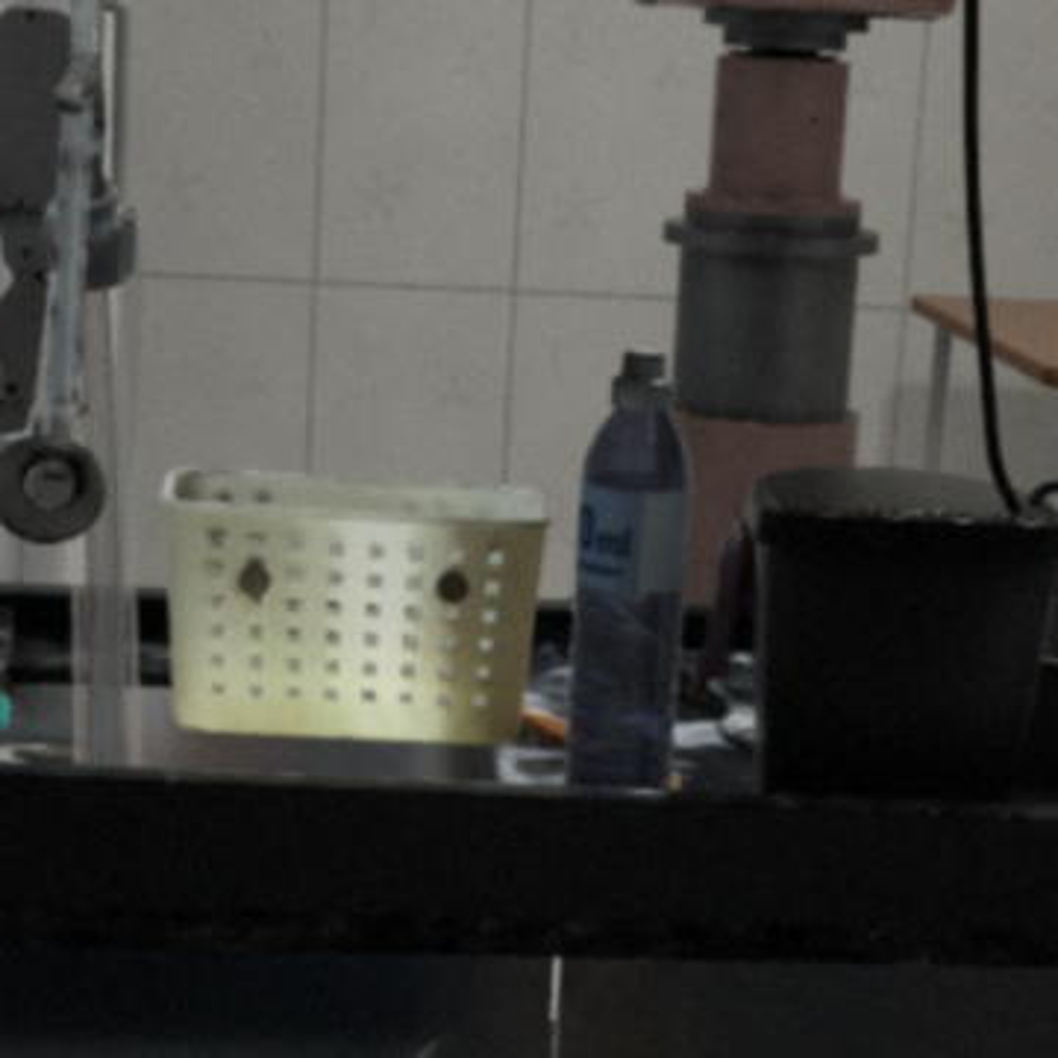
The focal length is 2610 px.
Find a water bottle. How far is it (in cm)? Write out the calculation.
Pixel: (606, 618)
Edge pixels: (576, 596), (684, 602)
Apparent size = √((684 − 576)² + (602 − 596)²) = 108 px
Actual size ≈ 5.2 cm
Depth = focal length × actual size ÷ apparent size = 2610 × 5.2 ÷ 108 = 125.7 cm
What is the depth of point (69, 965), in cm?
129.4
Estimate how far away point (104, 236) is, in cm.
129.2
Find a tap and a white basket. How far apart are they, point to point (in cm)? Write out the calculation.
Tap: at (60, 465), depth ≈ 111.2 cm
White basket: at (459, 697), depth ≈ 115.4 cm
Gap in the image plane ≈ 19.7 cm
Depth gap = 115.4 − 111.2 = 4.2 cm
Straight-line distance = √(gap in the image plane² + depth gap²) = √(19.7² + 4.2²) = 20.1 cm
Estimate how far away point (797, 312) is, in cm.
193.8
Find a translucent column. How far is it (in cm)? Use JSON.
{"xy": [104, 553], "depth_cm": 134.6}
